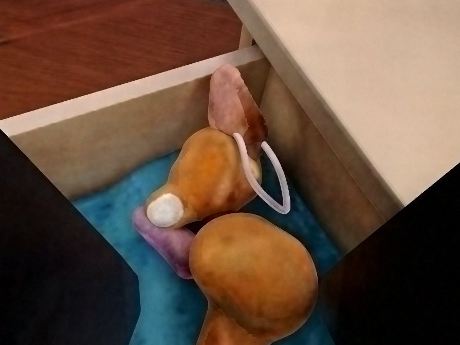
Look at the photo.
Input: Euclidean distance, fingertips → pixel (261, 69) in centimetres? No need to be exact. Write numbers in words.
Output: Seven centimetres
Input: Pixel (300, 1) — left of the gripper or not?
Output: No
Input: How much more forward travel do the fingers need to be level with pixel (300, 1) in centimetres? No need to be exact. Write numbers in words.
Output: Two centimetres
Input: As viewed from the wrist camera, by how much is pixel (300, 1) above or below the gripper's line in centimetres? No need to be exact. Write numbers in words.
Output: Up: eight centimetres
